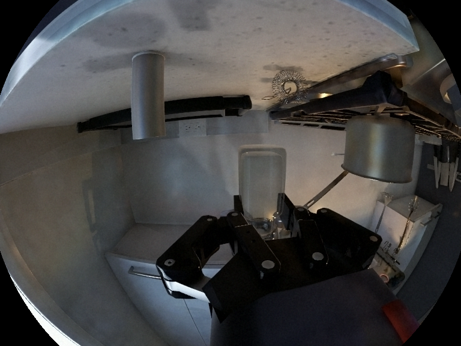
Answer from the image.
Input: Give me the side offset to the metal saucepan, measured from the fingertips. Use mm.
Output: Right 207 millimetres
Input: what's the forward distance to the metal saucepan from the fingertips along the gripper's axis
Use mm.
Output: ~47 millimetres
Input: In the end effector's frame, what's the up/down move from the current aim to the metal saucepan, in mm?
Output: Up 48 millimetres
